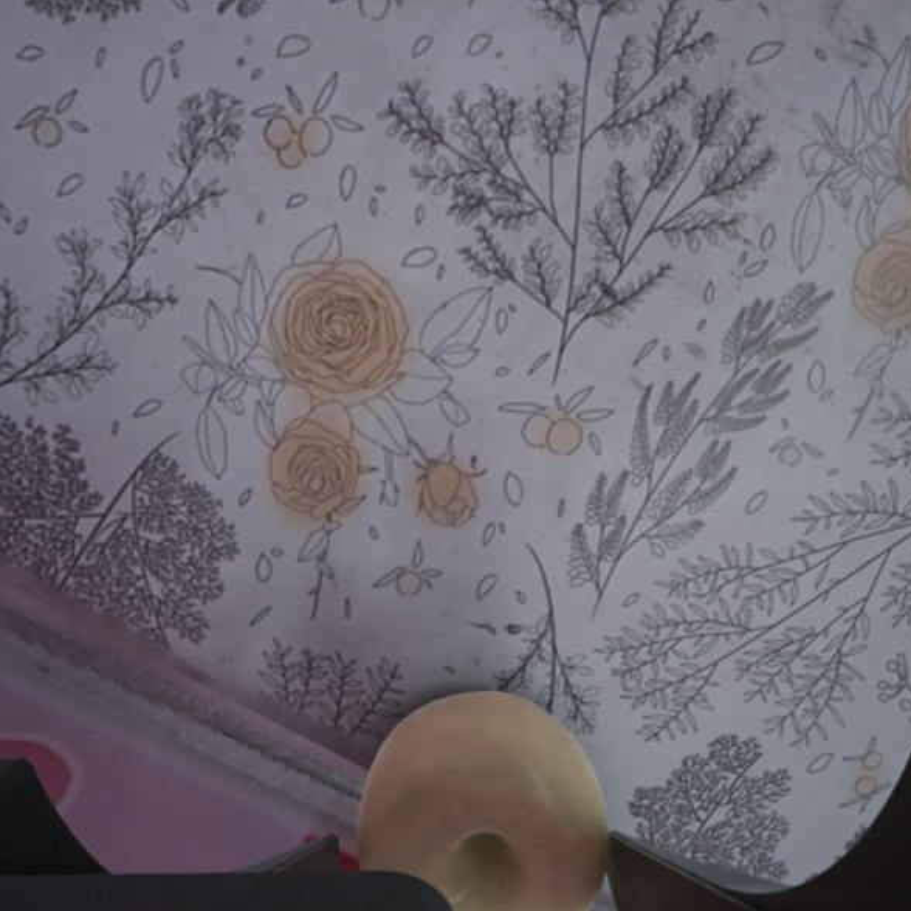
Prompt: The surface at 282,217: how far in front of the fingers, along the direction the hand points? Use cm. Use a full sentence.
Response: The along-axis distance from the fingertips to the surface at 282,217 works out to 4 cm.

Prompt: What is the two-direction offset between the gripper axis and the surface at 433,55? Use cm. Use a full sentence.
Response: Lining up the fingers on the surface at 433,55 means moving them 1 cm left and 21 cm up.

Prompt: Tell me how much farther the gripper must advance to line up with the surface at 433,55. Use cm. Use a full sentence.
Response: Depth-wise, along the approach, the surface at 433,55 lies in front of the fingers by 4 cm.

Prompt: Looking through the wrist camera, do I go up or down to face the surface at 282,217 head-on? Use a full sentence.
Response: To be aimed dead at the surface at 282,217, I should move in my camera view up.

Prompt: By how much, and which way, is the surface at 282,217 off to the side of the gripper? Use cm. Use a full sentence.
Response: Compared with the fingertips, the surface at 282,217 sits off to the side by 5 cm left.

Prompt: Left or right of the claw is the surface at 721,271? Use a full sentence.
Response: From the hand's current position, the surface at 721,271 is to the right.

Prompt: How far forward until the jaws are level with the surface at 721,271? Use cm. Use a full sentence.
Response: Along the gripper's pointing direction, the surface at 721,271 lies ahead of the fingertips by 4 cm.

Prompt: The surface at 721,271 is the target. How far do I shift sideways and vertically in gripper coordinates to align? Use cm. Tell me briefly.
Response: Move the gripper 7 cm right and 16 cm up.

